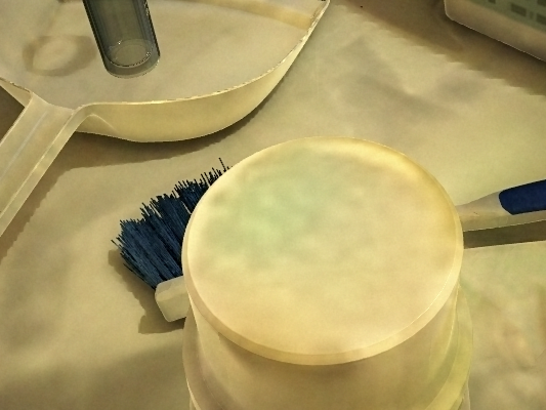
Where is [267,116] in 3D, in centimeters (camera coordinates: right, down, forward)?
(-0.4, -6.1, 49.8)

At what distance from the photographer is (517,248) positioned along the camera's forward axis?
0.407 metres

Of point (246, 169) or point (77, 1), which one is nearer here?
point (246, 169)

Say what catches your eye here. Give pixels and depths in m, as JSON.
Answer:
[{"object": "blue brush", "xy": [158, 235], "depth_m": 0.408}]

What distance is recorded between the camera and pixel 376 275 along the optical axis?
14.5cm

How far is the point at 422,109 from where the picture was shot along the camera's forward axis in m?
0.489

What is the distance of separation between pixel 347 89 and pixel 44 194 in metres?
0.216

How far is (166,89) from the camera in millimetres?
522

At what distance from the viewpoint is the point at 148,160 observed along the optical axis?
481mm

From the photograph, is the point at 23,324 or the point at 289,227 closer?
the point at 289,227

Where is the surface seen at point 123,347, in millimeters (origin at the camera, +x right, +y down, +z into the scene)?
(-80, 77, 392)

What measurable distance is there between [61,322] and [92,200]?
0.089 meters

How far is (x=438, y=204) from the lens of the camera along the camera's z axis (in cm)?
15.4

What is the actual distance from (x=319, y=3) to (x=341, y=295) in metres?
0.455

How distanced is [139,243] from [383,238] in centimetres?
27.0

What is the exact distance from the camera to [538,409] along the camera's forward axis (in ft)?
1.120

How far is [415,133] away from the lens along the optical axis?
0.475 metres

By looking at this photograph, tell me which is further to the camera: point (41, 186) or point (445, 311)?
point (41, 186)
